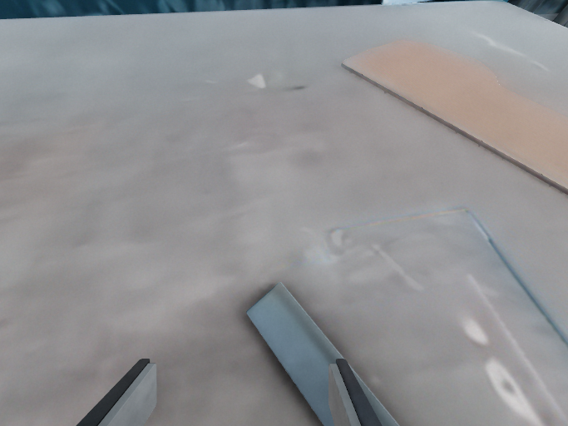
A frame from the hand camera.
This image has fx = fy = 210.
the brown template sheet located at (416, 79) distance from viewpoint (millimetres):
324
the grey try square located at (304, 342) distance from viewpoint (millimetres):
131
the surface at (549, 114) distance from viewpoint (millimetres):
290
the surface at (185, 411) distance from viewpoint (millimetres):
120
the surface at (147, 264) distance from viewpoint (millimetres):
161
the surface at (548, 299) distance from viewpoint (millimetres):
168
